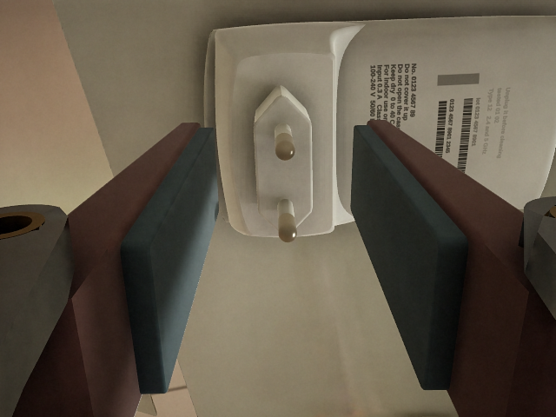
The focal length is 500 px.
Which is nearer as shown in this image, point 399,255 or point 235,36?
point 399,255

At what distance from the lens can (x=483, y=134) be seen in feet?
0.50

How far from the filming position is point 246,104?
5.15 inches

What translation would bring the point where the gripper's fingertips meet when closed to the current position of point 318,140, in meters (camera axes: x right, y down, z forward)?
(0.010, -0.010, 0.026)

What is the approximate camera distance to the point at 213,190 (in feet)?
0.34

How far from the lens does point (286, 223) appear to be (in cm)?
10.6

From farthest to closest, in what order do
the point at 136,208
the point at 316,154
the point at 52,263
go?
the point at 316,154 > the point at 136,208 > the point at 52,263

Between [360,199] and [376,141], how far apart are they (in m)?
0.01

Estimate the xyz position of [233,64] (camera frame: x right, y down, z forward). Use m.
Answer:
(-0.011, -0.037, 0.128)

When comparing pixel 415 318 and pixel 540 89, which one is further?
pixel 540 89

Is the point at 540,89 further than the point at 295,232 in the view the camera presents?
Yes

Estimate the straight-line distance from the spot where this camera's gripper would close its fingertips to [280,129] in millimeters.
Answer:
9

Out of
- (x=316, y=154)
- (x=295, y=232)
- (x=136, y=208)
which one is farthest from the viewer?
(x=316, y=154)

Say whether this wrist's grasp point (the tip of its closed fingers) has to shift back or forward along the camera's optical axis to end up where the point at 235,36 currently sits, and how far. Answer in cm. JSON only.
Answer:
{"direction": "forward", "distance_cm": 2.9}

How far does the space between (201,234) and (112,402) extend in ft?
0.13

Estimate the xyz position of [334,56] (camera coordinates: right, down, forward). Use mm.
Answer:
(14, -39, 127)

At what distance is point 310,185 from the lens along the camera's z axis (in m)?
0.12

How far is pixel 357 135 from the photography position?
10.1cm

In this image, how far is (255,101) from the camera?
0.428 feet

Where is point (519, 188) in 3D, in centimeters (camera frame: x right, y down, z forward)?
(7.9, -0.6, 16.3)

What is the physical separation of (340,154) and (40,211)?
116mm

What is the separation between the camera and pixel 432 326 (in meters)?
0.05

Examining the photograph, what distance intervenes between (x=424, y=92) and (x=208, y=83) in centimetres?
6.3

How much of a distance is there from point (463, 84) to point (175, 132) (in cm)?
9.2

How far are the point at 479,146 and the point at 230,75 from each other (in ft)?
0.26

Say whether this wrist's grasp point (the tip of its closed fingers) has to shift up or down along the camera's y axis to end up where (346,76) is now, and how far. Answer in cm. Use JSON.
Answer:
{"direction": "up", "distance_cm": 3.0}

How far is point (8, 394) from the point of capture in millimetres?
26
